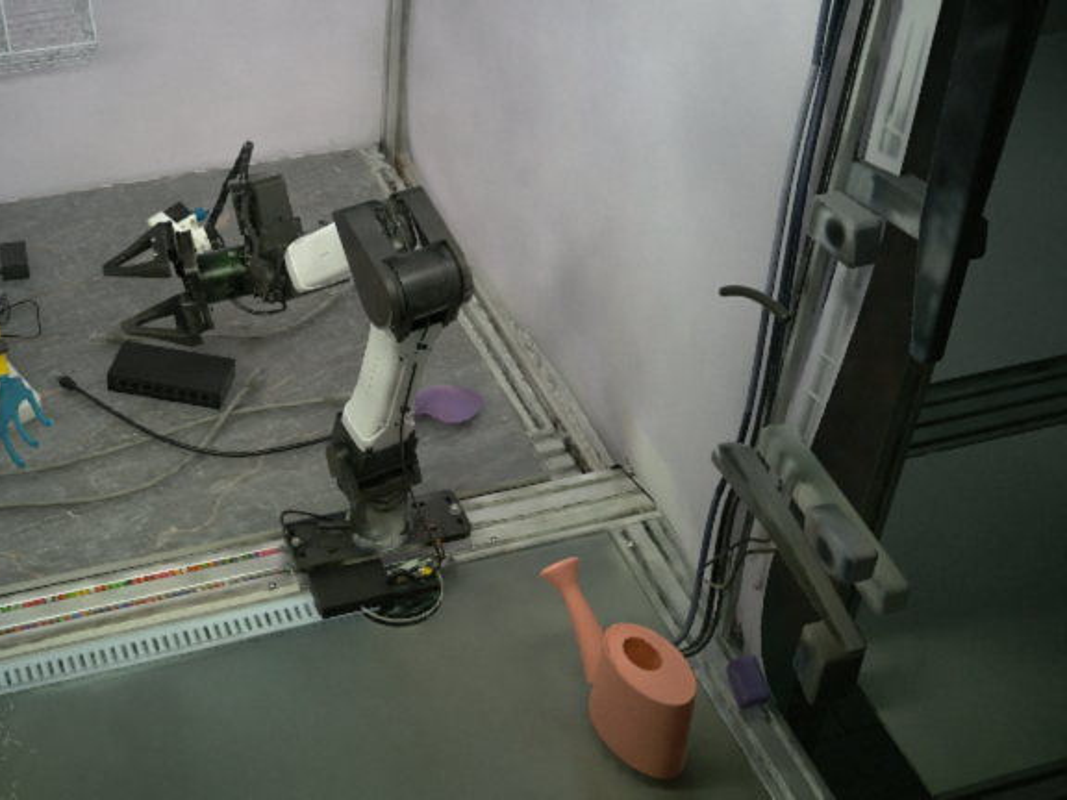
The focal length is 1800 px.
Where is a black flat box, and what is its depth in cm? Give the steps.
Position in the image: (169, 376)
Endpoints: (111, 364), (231, 385)
Size in pixels = √((231 − 111)² + (385 − 364)²) = 122 px
Physical size ≈ 14.6 cm
Depth = focal length × physical size / size in pixels = 1800 × 14.6 / 122 = 215.4 cm
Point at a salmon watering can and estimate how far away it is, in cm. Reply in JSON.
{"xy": [660, 686], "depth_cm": 169.7}
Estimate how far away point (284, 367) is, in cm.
220.5
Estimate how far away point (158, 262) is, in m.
1.922
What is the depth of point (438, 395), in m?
2.132
